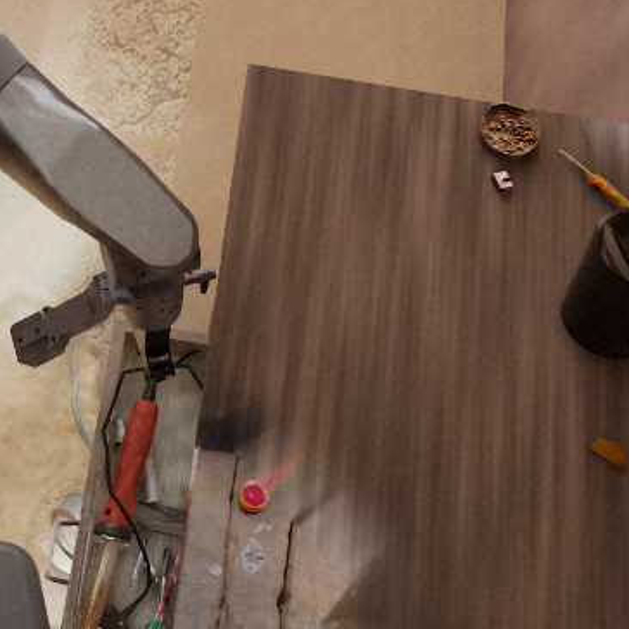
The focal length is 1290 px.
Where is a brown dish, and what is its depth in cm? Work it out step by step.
Pixel: (512, 125)
Edge pixels: (482, 118), (537, 145)
Apparent size = √((537 - 482)² + (145 - 118)²) = 61 px
Actual size ≈ 7.6 cm
Depth = focal length · actual size / apparent size = 1290 · 7.6 / 61 = 160.7 cm
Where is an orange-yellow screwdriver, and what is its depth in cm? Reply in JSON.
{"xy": [621, 203], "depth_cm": 156.8}
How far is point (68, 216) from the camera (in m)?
1.055
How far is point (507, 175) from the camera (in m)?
1.565
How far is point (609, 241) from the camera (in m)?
1.447
